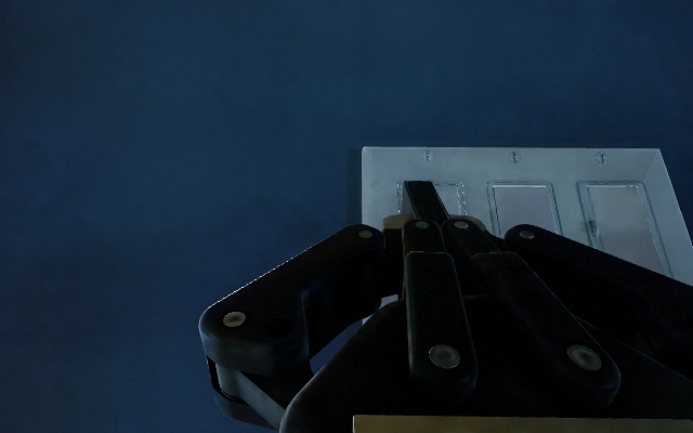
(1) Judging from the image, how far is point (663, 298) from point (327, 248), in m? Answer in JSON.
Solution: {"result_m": 0.082}
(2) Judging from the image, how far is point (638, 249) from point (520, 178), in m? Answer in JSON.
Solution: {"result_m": 0.063}
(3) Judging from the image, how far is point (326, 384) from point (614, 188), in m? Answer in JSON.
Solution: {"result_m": 0.195}
